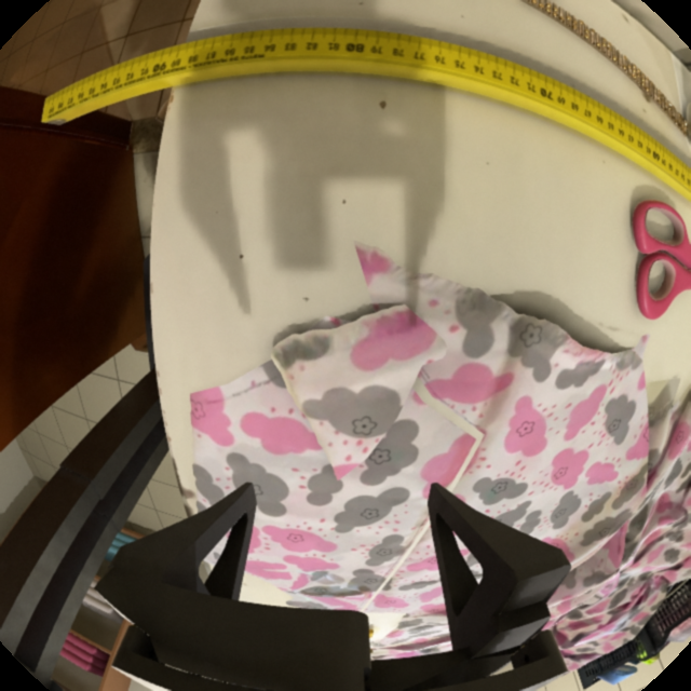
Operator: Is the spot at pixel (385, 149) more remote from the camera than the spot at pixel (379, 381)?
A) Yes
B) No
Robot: B
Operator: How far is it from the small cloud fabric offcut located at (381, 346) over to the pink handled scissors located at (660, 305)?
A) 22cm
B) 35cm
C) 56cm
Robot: A
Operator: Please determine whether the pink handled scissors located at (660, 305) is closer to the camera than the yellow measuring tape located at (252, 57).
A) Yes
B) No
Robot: B
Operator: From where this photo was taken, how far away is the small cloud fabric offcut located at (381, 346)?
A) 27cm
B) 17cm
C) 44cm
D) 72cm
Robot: B
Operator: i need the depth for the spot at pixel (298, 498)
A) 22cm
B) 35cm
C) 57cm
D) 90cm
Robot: A
